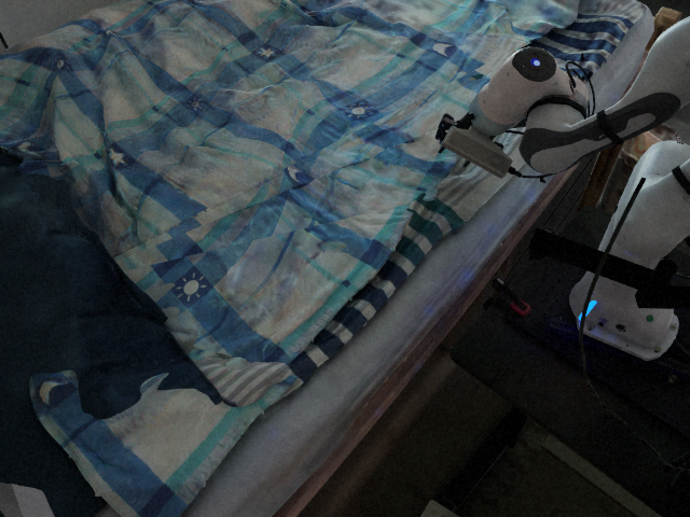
> Quick one: depth of the spot at pixel (376, 237)?
1.23 m.
> Of the spot at pixel (541, 338) and the spot at pixel (320, 375), which lies nearer to the camera?
The spot at pixel (320, 375).
> depth of the spot at pixel (50, 447)
1.01 m.
> I need to know which of the spot at pixel (412, 205) and the spot at pixel (271, 85) is farther from the camera.
The spot at pixel (271, 85).
